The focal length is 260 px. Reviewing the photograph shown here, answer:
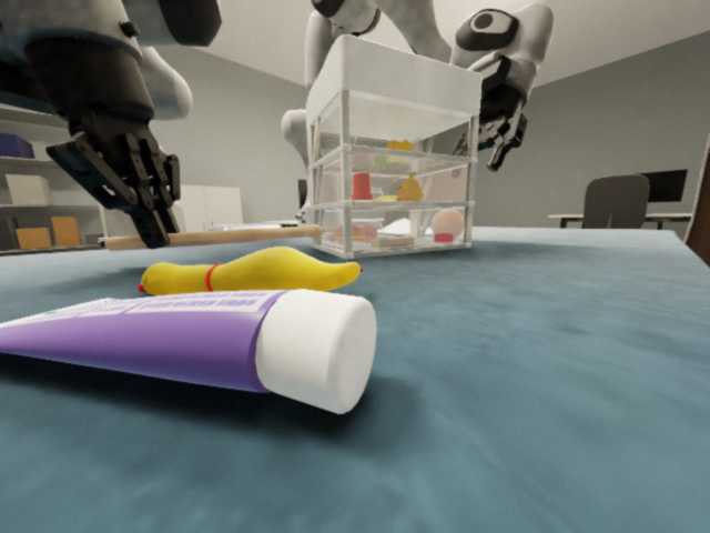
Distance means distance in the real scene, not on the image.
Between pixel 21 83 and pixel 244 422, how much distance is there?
366mm

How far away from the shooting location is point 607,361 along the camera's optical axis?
0.293 feet

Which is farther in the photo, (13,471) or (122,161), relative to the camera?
(122,161)

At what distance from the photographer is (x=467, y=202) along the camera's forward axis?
15.14 inches

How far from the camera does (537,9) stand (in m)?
0.487

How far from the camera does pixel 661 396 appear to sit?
0.071 metres

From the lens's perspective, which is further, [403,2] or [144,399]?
[403,2]

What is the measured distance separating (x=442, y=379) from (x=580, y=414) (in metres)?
0.034

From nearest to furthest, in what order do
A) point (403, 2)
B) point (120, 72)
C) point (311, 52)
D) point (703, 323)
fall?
point (703, 323) < point (120, 72) < point (403, 2) < point (311, 52)

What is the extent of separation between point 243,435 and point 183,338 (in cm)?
2.9

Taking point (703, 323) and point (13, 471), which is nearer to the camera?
point (13, 471)

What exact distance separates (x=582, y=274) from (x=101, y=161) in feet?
1.351

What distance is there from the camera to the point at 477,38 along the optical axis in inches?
19.46

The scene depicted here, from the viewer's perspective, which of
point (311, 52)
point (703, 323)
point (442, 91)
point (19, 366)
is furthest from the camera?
point (311, 52)

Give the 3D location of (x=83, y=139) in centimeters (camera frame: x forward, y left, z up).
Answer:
(21.3, 22.2, 10.4)

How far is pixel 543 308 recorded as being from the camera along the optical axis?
142 millimetres

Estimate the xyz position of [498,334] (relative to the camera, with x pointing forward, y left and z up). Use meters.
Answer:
(0.112, -0.062, -0.029)

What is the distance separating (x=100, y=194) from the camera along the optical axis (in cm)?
23.1

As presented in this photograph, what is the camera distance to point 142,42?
30.8cm

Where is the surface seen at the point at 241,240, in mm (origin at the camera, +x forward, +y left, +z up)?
(282, 123, 28)

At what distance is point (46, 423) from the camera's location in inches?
2.70

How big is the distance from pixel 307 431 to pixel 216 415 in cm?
2.6

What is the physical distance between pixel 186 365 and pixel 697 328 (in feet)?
0.648
